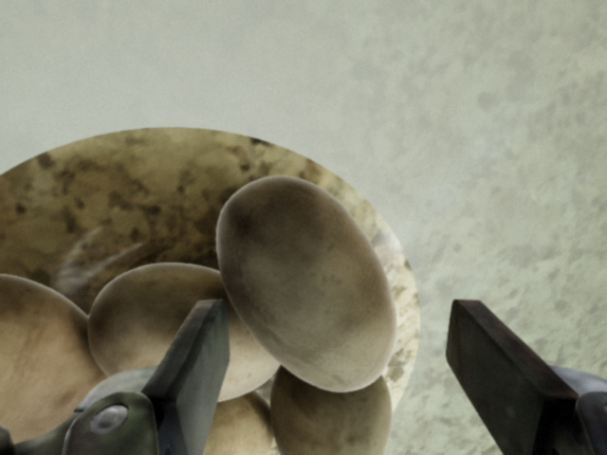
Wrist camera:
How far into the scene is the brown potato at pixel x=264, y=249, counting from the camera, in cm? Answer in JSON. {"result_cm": 8.4}
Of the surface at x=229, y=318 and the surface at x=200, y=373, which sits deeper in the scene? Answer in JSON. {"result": "surface at x=229, y=318"}
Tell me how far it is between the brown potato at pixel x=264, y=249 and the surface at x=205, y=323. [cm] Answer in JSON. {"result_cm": 2.3}
